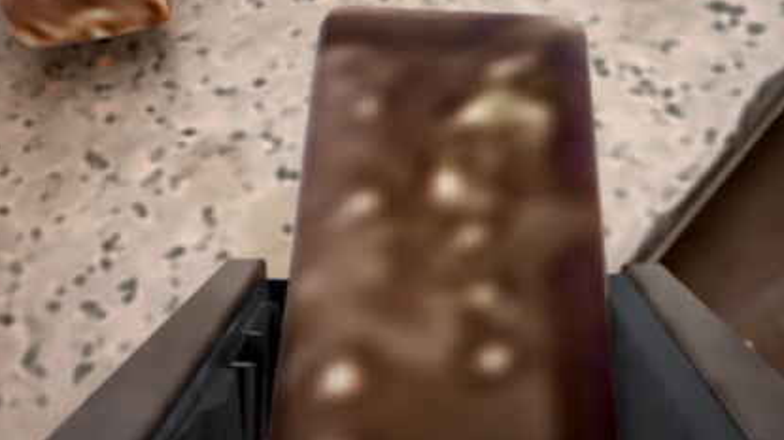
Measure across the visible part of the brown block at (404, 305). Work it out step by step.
Actual size ≈ 2.8 cm
Opposite edges: (285, 300), (607, 316)
Size in the image = sqrt((607 - 285)^2 + (316 - 300)^2) = 322 px
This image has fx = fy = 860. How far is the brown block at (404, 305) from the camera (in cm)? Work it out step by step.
Depth = focal length * actual size / size in the image = 860 * 2.8 / 322 = 7.5 cm
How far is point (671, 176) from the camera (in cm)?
15.4
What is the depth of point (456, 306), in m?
0.07
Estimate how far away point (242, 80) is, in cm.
17.5
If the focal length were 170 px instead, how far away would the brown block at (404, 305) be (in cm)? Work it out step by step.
Depth = focal length * actual size / size in the image = 170 * 2.8 / 322 = 1.5 cm
